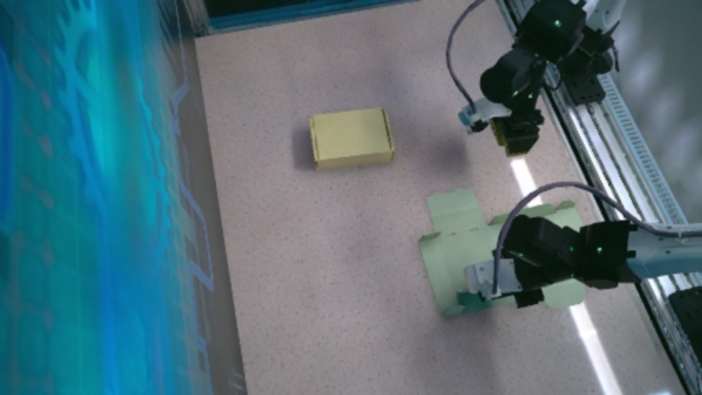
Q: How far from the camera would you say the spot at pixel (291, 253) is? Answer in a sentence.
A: From the viewpoint of this photo, the spot at pixel (291, 253) is 97.5 cm away.
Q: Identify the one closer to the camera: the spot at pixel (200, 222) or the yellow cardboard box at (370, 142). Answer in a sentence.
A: Looking at the spot at pixel (200, 222) and the yellow cardboard box at (370, 142), what sits nearer the lens is the spot at pixel (200, 222).
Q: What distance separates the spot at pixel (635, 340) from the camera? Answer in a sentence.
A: The camera is separated from the spot at pixel (635, 340) by 92.3 cm.
